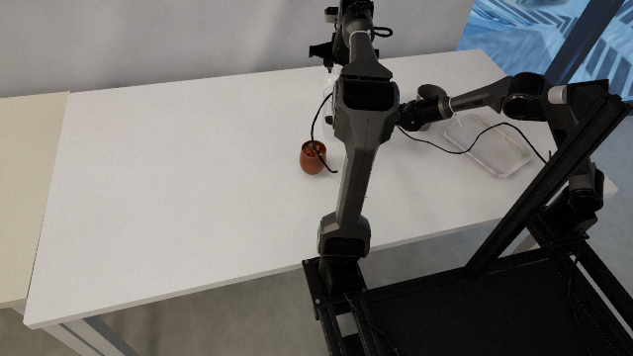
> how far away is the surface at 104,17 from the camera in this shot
110.4 cm
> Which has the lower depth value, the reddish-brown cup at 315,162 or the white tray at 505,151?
the reddish-brown cup
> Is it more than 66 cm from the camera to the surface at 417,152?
yes
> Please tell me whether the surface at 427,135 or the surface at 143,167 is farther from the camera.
the surface at 427,135
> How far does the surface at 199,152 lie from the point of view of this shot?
106.6 cm
